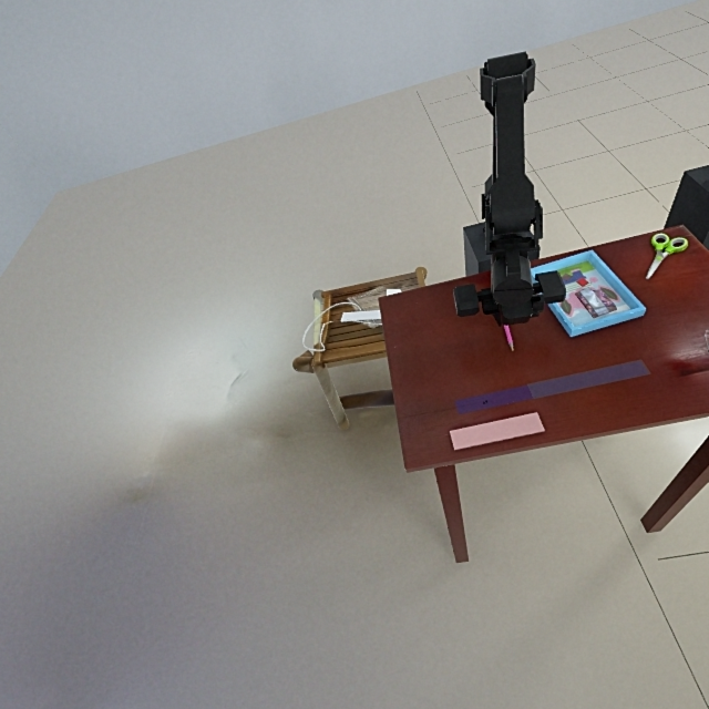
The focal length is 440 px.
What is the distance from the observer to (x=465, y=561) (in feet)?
4.313

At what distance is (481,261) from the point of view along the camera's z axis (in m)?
1.002

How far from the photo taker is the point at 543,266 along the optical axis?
0.918m

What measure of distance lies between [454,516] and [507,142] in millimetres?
774

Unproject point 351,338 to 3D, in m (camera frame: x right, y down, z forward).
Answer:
(-0.009, -0.052, 1.425)

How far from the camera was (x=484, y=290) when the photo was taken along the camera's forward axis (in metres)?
0.805

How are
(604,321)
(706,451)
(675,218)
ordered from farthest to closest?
1. (675,218)
2. (706,451)
3. (604,321)

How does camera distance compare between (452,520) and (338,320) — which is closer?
(452,520)

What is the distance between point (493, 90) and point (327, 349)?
2.966 feet

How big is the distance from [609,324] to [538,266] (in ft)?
0.625

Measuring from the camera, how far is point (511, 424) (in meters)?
0.736

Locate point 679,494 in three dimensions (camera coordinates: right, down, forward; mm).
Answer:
(771, 332, 1036)

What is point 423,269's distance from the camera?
1551 millimetres

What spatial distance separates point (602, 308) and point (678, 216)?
48.6cm

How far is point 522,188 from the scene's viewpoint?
2.093 ft

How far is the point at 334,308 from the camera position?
1.534 meters

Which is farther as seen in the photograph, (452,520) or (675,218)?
(675,218)
